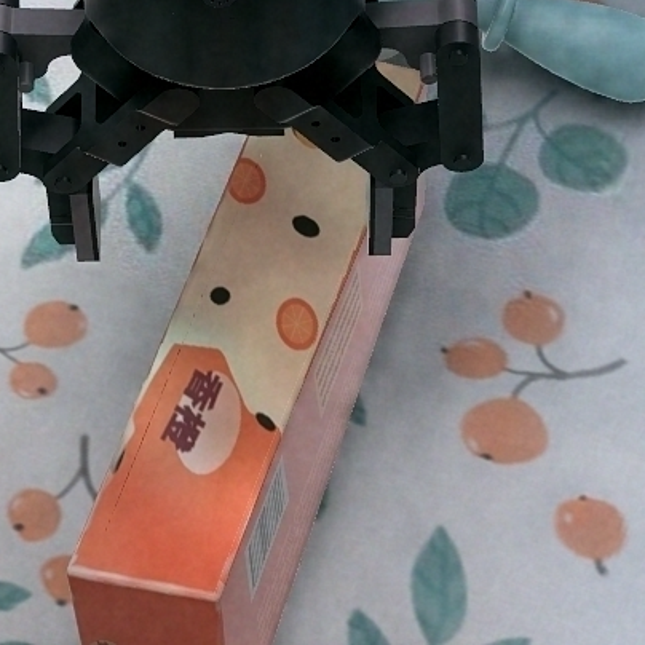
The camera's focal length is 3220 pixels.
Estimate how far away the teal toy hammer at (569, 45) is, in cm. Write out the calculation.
Real span ≈ 2.8 cm
Edges: (559, 76), (584, 1)
Apparent span = √((584 − 559)² + (76 − 1)²) = 79 px
Distance = focal length × real span ÷ apparent span = 3220 × 2.8 ÷ 79 = 114.1 cm
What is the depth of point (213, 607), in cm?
98.2
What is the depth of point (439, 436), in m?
1.105
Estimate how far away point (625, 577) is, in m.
1.074
